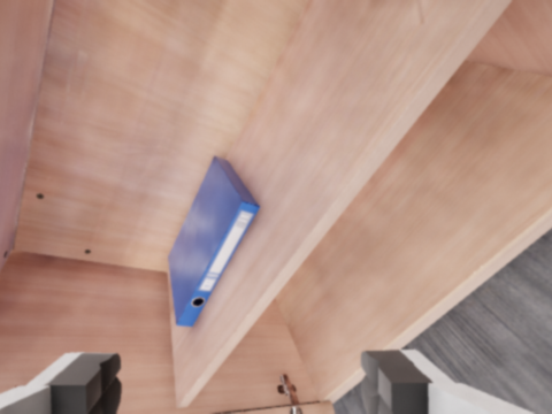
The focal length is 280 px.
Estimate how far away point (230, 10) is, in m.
0.512
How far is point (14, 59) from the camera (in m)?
0.362
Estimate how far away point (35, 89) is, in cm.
48.3
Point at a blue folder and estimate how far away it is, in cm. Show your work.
Location: (196, 255)
Opposite edges: (174, 316), (239, 177)
Apparent span = √((239 − 174)² + (316 − 177)²) = 153 px
Real span ≈ 33.3 cm
Depth = focal length × real span ÷ apparent span = 280 × 33.3 ÷ 153 = 60.9 cm
